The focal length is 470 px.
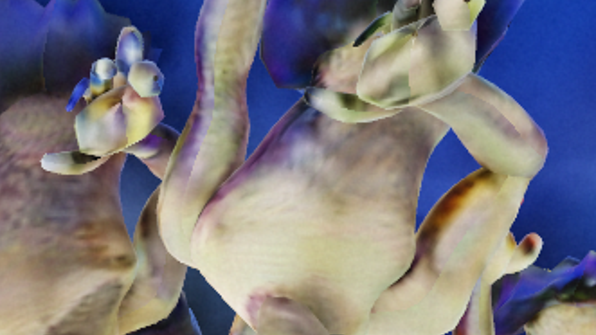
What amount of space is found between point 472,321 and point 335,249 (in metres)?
0.085

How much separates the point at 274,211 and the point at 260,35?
0.047 m

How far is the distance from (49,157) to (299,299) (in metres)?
0.059

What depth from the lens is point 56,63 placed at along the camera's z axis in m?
0.125

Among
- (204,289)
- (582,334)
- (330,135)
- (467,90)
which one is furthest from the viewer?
(204,289)

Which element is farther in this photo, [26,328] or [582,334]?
[582,334]

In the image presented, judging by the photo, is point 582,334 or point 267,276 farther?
point 582,334

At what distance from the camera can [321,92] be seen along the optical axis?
0.244 ft

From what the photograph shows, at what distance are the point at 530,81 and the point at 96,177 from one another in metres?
0.144

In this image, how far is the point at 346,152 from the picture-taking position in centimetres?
10.1

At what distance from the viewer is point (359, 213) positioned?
9.6 cm

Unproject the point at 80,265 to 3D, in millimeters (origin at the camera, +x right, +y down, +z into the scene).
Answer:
(-54, 24, 115)

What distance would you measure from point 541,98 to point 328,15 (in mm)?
95

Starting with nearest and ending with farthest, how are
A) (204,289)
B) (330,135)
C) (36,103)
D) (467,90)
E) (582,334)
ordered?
(467,90)
(330,135)
(36,103)
(582,334)
(204,289)

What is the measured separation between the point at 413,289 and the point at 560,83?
0.353ft

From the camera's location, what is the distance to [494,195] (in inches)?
3.88

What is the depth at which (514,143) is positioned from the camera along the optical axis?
9.2 centimetres

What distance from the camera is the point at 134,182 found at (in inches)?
6.77

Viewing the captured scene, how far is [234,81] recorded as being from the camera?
0.371ft

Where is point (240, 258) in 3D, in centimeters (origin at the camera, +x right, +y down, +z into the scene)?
(-1.2, 1.9, 9.6)

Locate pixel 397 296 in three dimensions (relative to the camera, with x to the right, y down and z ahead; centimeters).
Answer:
(2.2, 2.8, 10.0)

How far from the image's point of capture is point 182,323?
16.2cm

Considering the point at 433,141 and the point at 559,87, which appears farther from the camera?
the point at 559,87
